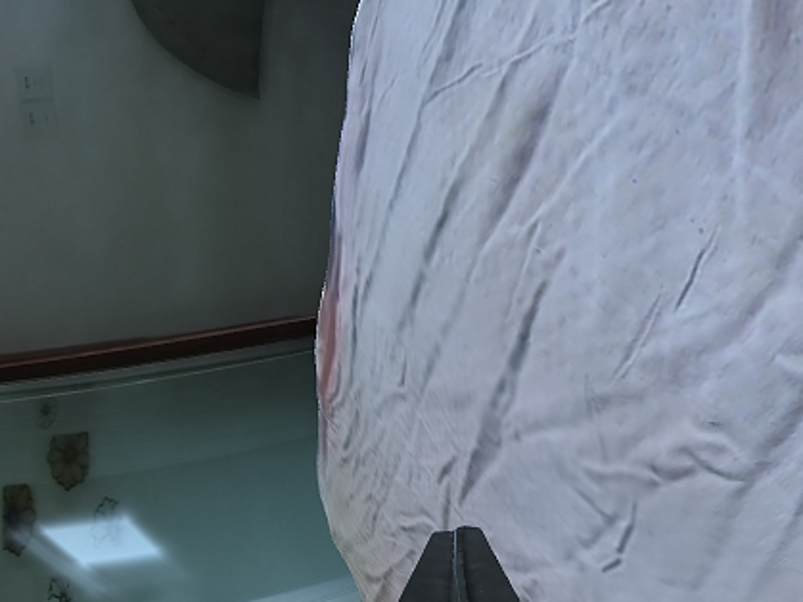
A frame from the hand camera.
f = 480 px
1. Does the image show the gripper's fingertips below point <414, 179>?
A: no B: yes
B
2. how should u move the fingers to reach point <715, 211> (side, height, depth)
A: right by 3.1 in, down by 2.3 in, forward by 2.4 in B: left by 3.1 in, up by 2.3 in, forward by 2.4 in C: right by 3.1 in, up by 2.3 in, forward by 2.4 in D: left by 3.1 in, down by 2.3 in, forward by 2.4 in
C
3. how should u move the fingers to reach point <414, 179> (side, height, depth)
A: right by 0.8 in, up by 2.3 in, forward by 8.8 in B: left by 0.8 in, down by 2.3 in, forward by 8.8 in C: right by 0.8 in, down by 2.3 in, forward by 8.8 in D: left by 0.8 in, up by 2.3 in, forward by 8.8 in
D
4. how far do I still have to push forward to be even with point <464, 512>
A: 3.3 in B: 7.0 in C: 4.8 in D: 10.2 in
B
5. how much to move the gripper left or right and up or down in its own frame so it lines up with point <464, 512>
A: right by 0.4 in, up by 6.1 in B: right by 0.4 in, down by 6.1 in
B
